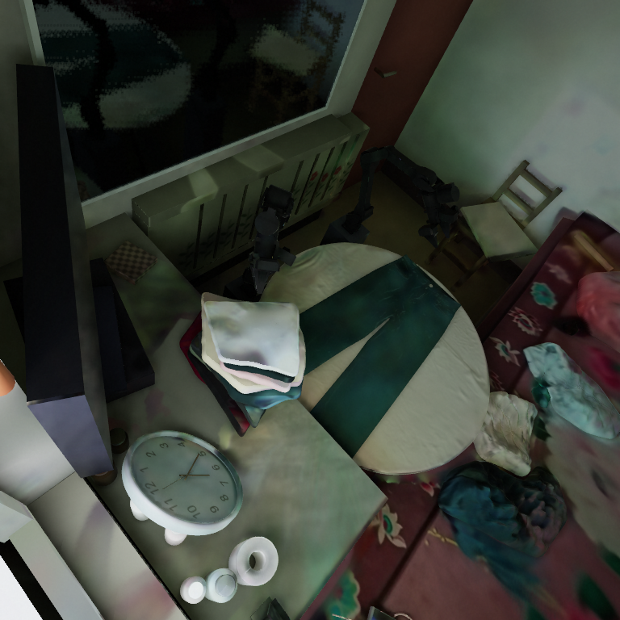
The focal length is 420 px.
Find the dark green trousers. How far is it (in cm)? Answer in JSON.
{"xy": [416, 337], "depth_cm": 170.7}
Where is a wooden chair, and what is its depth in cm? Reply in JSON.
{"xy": [468, 227], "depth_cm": 266.5}
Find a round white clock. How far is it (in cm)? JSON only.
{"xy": [180, 498], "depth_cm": 97.4}
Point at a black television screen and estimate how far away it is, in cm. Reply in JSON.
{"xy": [64, 396], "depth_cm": 57.5}
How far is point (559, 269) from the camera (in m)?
2.335
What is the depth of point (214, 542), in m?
1.096
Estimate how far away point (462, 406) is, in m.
1.606
